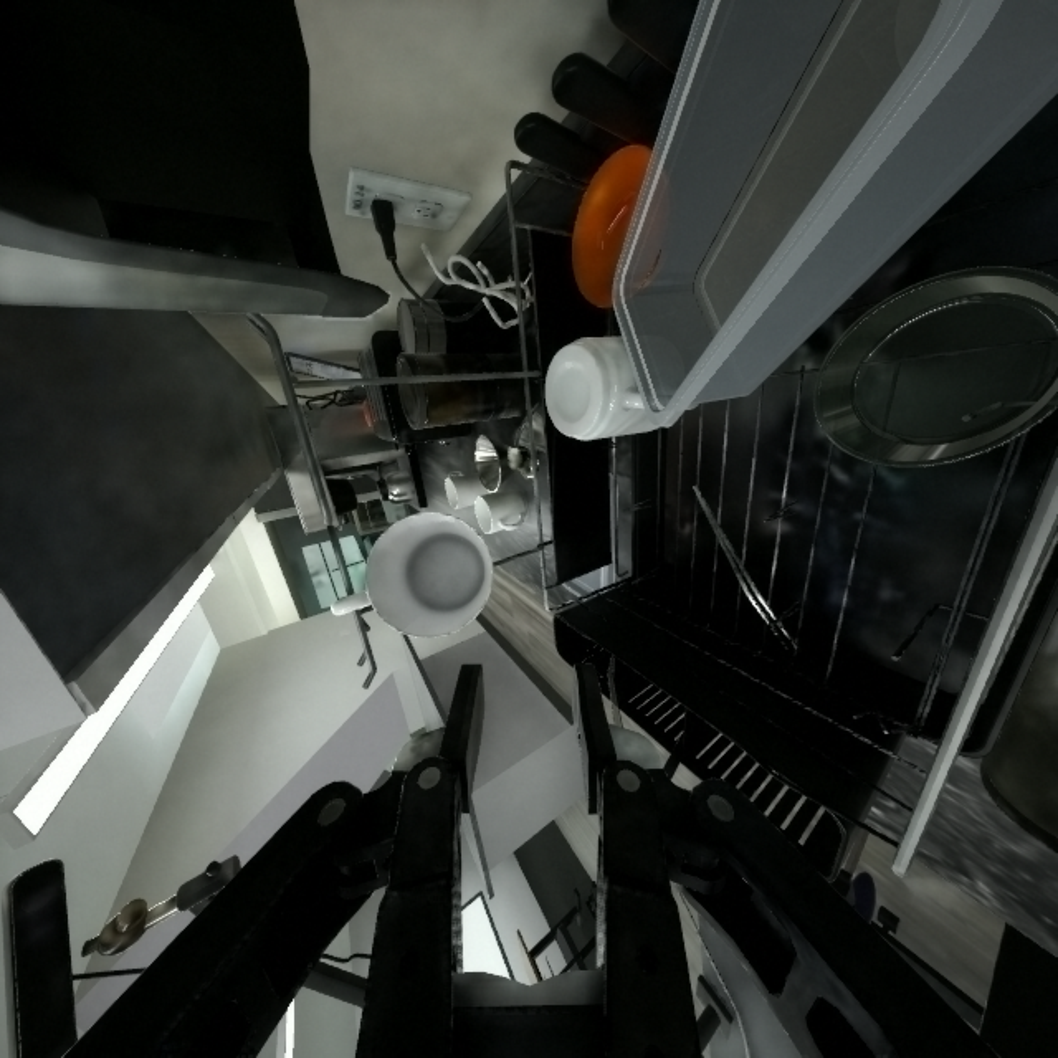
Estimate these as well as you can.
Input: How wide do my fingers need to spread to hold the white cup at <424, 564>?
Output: Around 7.0cm
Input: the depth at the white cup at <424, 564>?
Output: Around 26.6cm
